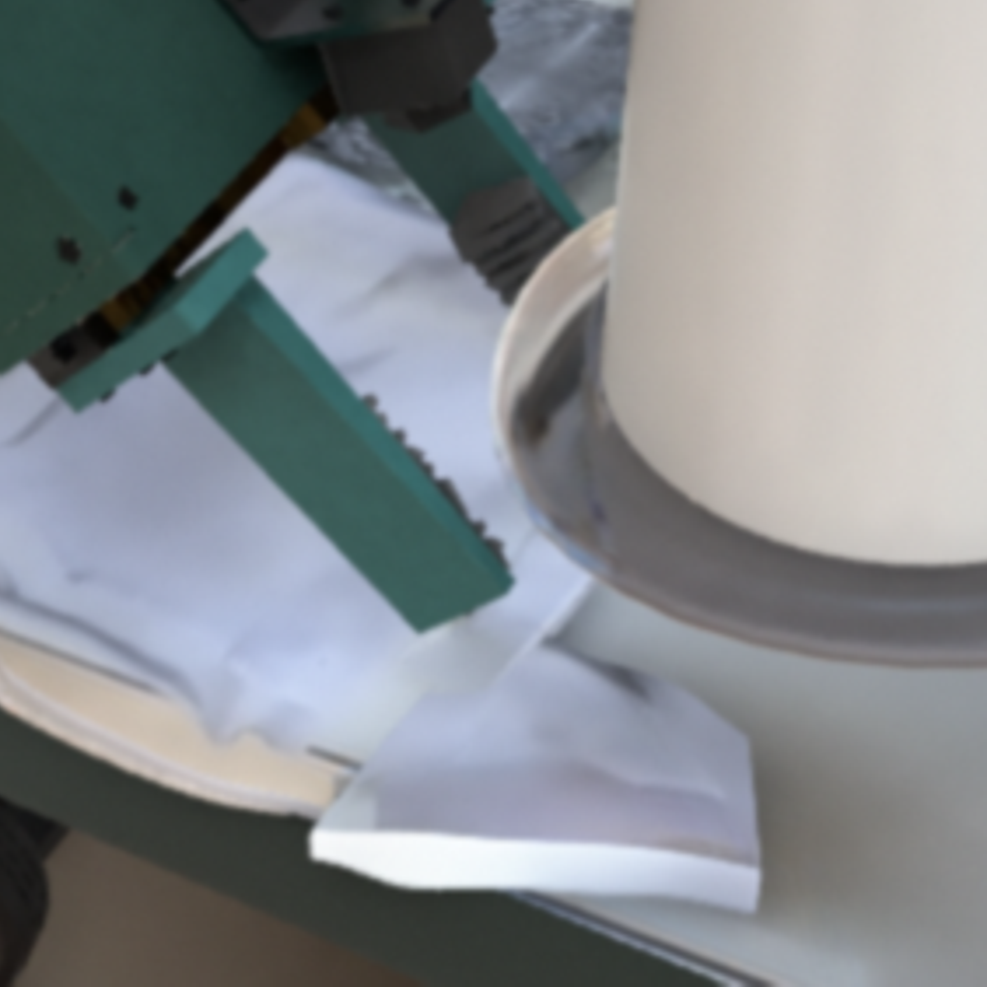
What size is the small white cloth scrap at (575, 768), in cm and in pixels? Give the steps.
Actual size ≈ 7.5 cm
Endpoints: (371, 753), (752, 781)
Size in pixels = √((752 − 371)² + (781 − 753)²) = 382 px
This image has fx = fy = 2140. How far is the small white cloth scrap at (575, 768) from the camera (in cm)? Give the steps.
Depth = focal length × actual size ÷ size in pixels = 2140 × 7.5 ÷ 382 = 42.0 cm
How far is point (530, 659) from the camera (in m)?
0.450
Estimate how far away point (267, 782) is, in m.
0.428
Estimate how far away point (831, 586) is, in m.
0.296
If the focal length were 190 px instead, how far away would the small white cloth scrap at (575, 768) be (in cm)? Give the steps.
Depth = focal length × actual size ÷ size in pixels = 190 × 7.5 ÷ 382 = 3.7 cm
